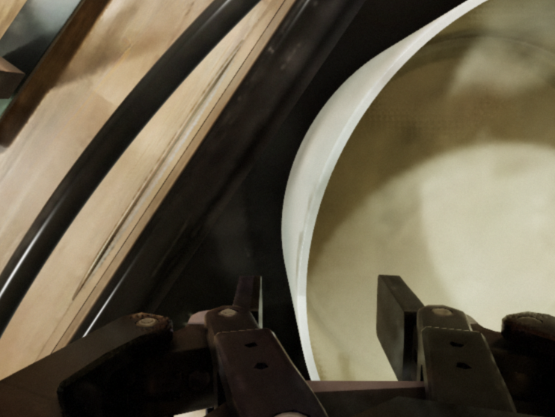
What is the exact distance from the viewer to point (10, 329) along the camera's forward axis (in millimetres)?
1202

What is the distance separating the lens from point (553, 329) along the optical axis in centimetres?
10.8

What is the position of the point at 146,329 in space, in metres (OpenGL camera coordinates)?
(-0.029, -0.027, -0.110)

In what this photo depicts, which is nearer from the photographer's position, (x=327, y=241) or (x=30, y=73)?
(x=327, y=241)

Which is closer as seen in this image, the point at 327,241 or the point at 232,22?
the point at 327,241

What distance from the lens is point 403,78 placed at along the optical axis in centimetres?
28.2

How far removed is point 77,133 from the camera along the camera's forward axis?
1.129 meters

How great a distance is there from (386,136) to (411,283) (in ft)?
0.311

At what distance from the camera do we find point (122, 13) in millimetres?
1090

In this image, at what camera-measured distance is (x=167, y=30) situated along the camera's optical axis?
1.112 metres

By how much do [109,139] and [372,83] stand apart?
22.1cm

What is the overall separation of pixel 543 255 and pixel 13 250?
3.805ft

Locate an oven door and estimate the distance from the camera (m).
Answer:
(206, 26), 0.335 m

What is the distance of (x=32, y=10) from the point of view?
37.95 inches

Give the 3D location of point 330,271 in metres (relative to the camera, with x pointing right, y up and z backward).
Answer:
(0.033, -0.038, -0.301)

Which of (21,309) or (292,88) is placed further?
(21,309)

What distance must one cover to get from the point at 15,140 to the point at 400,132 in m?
1.062

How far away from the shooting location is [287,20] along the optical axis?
0.901 feet
